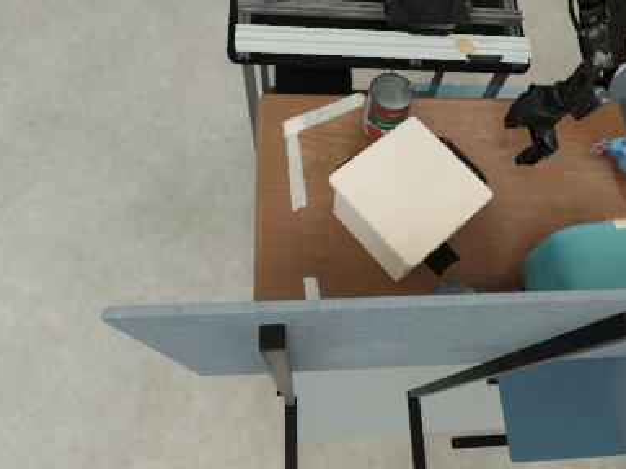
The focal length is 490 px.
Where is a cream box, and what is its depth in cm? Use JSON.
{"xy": [405, 214], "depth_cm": 57.9}
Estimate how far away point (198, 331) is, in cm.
39.3
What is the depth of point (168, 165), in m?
1.41
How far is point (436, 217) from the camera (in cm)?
58.2
